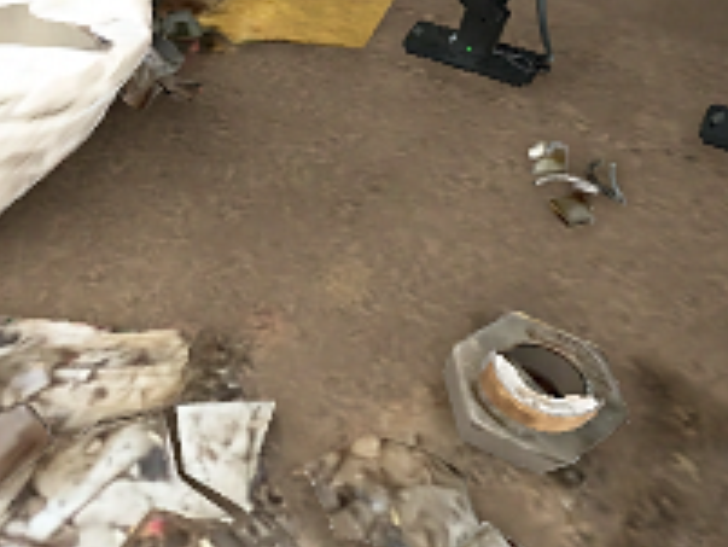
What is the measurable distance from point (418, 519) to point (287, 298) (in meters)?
0.287

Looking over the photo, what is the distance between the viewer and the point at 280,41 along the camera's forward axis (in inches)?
41.62

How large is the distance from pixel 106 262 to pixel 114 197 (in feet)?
0.378

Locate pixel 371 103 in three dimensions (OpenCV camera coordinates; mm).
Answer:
(-16, -251, 996)

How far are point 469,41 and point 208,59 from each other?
392 mm

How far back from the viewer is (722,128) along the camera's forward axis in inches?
41.09

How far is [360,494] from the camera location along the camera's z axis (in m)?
0.599

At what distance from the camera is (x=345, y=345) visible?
0.723 metres

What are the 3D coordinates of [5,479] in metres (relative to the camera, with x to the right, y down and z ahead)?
(-0.354, 0.205, 0.512)

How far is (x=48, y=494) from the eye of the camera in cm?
52.8

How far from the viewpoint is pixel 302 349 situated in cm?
70.7

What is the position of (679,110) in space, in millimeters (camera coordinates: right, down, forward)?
(395, -220, 1087)

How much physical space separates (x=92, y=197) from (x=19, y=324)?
0.230m

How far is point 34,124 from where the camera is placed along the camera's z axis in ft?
2.004

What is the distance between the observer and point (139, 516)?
540 millimetres

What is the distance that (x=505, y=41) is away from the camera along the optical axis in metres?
1.139
